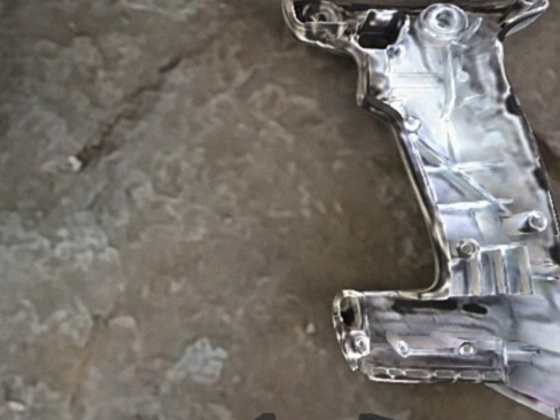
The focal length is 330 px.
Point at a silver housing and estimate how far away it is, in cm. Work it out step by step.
Pixel: (542, 362)
Opposite edges: (418, 5), (469, 383)
Size in pixels = √((469 − 418)² + (383 − 5)²) = 381 px
True size ≈ 14.1 cm
Distance = focal length × true size ÷ size in pixels = 330 × 14.1 ÷ 381 = 12.2 cm
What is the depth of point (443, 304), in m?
0.127
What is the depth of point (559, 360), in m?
0.107
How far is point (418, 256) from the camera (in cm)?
13.2
